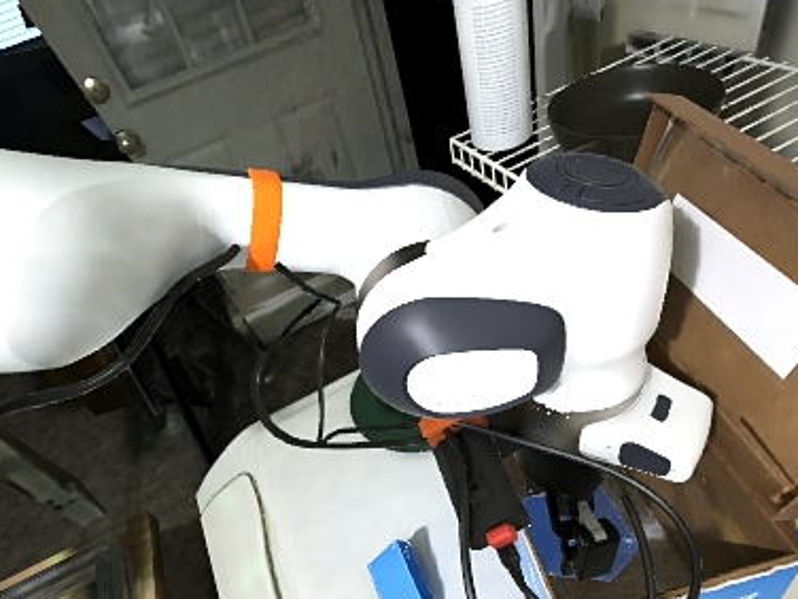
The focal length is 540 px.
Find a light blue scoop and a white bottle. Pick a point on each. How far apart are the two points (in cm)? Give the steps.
Light blue scoop: pixel (391, 580), depth ≈ 59.2 cm
White bottle: pixel (491, 90), depth ≈ 60.9 cm
Offset across the image ≈ 55.7 cm
Depth offset = 60.9 - 59.2 = 1.7 cm
Straight-line distance = √(offset across the image² + depth offset²) = √(55.7² + 1.7²) = 55.7 cm
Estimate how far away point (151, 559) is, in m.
0.90
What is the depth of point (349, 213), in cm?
35.5
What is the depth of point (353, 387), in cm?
87.5
